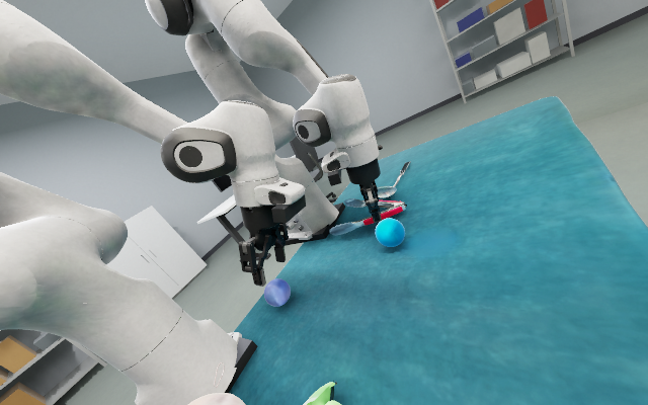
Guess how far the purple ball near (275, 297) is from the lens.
In this image, the depth of the purple ball near (275, 297) is roughly 0.515 m.

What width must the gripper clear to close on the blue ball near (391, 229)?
The blue ball near (391, 229) is approximately 0.058 m in width.

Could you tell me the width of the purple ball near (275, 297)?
The width of the purple ball near (275, 297) is 0.059 m.

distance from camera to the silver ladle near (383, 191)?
From the look of it, the silver ladle near (383, 191) is 0.682 m from the camera.

